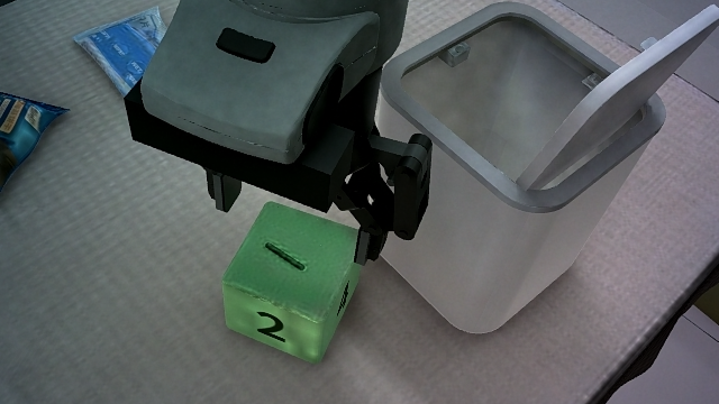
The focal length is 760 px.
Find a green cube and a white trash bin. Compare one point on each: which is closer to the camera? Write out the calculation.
Green cube: at (284, 282), depth ≈ 48.3 cm
White trash bin: at (526, 214), depth ≈ 41.8 cm
Compare the depths: 41.8 < 48.3
Answer: white trash bin
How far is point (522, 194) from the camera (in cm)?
41.4
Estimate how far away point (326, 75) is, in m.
0.28
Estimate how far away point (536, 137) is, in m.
0.57
